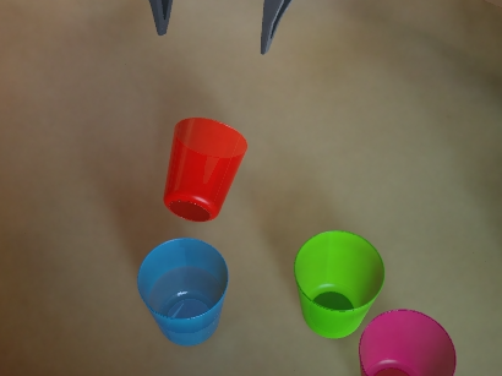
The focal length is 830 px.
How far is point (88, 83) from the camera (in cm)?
94.7
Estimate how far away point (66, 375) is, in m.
0.744
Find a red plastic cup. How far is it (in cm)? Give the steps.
Location: (192, 197)
Edge pixels: (197, 221), (213, 120)
Apparent size = √((213 - 197)² + (221 - 120)²) = 102 px
Actual size ≈ 10.2 cm
Depth = focal length · actual size / apparent size = 830 · 10.2 / 102 = 83.0 cm
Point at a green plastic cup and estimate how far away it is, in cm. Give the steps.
Location: (342, 284)
Edge pixels: (339, 230), (339, 337)
Apparent size = 337 - 230 = 107 px
Actual size ≈ 9.8 cm
Depth = focal length · actual size / apparent size = 830 · 9.8 / 107 = 76.0 cm
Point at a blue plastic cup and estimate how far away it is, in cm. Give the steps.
Location: (180, 271)
Edge pixels: (162, 243), (214, 331)
Apparent size = √((214 - 162)² + (331 - 243)²) = 102 px
Actual size ≈ 9.2 cm
Depth = focal length · actual size / apparent size = 830 · 9.2 / 102 = 74.9 cm
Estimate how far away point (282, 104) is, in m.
0.927
